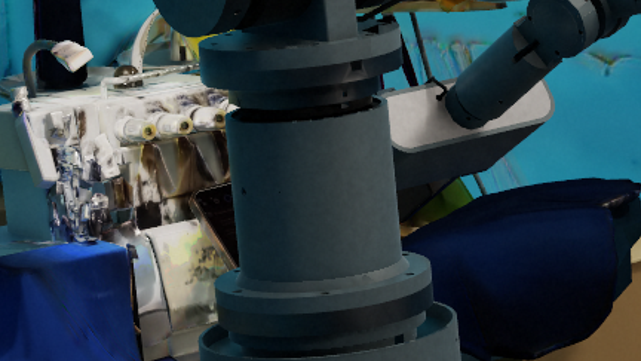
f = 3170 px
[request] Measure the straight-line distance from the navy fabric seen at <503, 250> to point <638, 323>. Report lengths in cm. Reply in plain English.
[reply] Looks like 23 cm.
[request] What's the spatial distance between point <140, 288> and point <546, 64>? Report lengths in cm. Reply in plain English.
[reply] Looks like 42 cm.
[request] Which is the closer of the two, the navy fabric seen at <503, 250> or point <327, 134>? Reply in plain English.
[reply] Going with point <327, 134>.
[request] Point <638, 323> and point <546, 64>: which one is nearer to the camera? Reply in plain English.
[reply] Going with point <546, 64>.
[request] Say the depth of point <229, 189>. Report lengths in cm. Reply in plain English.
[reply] 249 cm.
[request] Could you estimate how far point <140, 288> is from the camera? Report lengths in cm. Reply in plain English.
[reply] It's about 244 cm away.
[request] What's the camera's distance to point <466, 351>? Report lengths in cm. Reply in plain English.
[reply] It's about 239 cm away.
